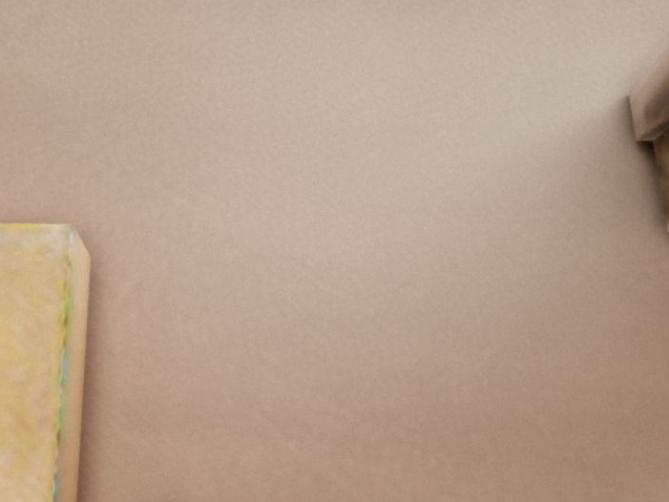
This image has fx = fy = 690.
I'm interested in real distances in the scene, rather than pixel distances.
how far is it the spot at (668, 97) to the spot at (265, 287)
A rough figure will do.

0.15 meters

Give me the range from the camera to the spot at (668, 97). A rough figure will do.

0.26 meters

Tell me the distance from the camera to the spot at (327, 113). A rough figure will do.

0.27 meters

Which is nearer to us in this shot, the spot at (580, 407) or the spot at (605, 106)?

The spot at (580, 407)

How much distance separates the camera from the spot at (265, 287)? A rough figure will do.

0.24 meters

